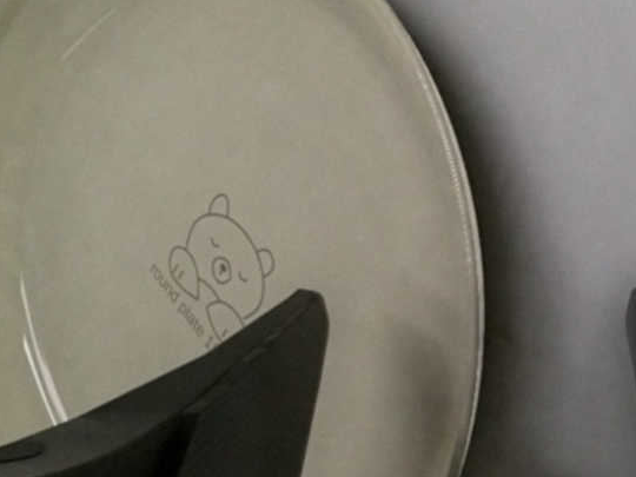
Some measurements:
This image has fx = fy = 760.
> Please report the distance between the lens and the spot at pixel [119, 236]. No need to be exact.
25 cm
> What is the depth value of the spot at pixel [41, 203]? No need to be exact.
27 cm
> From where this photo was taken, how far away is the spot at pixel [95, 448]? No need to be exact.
8 cm
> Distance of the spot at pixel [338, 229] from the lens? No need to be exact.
19 cm
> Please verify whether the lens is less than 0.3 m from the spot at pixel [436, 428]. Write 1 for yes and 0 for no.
1
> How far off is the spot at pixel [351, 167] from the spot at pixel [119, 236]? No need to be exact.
9 cm
